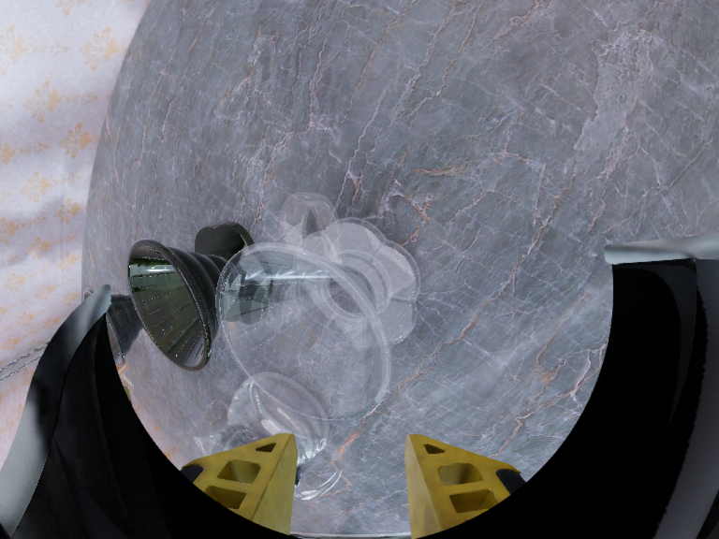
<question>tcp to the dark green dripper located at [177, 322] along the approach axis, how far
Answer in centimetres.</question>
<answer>13.8 centimetres</answer>
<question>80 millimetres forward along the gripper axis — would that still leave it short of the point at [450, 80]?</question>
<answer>yes</answer>
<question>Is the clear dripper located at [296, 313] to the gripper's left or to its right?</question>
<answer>left</answer>
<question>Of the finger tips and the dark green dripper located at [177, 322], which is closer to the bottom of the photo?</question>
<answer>the finger tips</answer>
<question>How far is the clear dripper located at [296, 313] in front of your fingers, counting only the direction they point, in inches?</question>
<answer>4.3 inches</answer>
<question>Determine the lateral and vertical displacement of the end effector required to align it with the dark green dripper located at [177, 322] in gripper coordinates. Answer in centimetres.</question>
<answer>15.3 centimetres left / 3.8 centimetres down</answer>
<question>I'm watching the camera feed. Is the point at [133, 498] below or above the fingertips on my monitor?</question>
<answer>below</answer>
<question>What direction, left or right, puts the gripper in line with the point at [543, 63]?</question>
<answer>right</answer>
